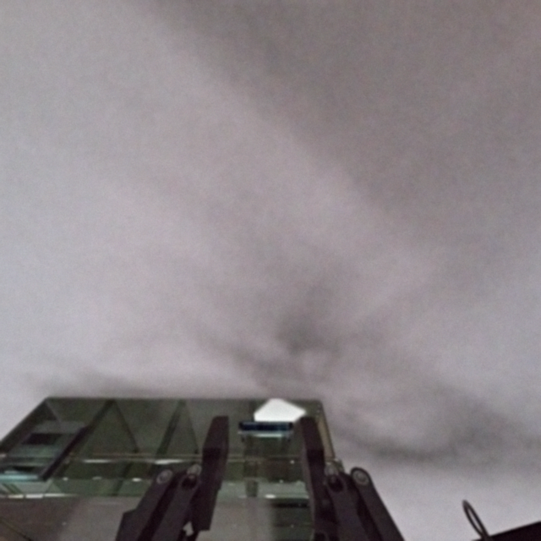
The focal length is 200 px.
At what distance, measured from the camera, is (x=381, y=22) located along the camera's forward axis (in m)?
0.063

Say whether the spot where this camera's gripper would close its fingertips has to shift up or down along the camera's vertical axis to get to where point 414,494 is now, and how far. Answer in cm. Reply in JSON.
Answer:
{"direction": "down", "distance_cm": 14.0}

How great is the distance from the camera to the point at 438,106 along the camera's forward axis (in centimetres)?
7.2

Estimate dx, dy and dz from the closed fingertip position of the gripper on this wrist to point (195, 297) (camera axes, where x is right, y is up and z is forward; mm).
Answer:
(-36, 69, 8)

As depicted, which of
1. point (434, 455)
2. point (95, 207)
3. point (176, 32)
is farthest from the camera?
point (434, 455)

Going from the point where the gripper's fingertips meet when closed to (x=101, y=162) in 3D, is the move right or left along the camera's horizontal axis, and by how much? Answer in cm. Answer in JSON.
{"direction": "left", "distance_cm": 6.4}

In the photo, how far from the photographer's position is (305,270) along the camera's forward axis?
0.326 feet

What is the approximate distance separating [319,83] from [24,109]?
10.6 centimetres

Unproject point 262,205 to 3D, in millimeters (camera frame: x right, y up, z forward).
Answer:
(-3, 28, 87)

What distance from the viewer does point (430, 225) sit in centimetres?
9.0

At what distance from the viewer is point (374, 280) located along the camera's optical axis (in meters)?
0.101

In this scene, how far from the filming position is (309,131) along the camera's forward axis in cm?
7.5

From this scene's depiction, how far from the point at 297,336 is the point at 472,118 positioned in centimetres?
11.8

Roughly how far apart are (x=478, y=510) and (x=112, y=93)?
44.7 cm

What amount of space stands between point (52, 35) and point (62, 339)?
0.453 ft

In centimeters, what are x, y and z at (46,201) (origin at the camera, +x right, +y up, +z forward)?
(-9.5, 2.9, 8.6)

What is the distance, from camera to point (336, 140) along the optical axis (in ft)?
0.251

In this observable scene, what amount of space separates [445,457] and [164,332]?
250 millimetres

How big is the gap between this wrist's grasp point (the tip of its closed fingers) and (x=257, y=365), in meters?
0.038

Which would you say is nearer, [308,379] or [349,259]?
[349,259]

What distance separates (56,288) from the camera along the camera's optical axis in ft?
0.343

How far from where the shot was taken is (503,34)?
0.210 feet

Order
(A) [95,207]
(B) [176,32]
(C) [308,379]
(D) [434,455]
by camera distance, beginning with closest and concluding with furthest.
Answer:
(B) [176,32] → (A) [95,207] → (C) [308,379] → (D) [434,455]

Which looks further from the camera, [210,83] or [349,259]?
[349,259]

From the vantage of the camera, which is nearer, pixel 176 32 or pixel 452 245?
pixel 176 32

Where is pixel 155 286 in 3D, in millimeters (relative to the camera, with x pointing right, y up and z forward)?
(-58, -8, 104)

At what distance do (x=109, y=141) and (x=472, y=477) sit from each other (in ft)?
1.182
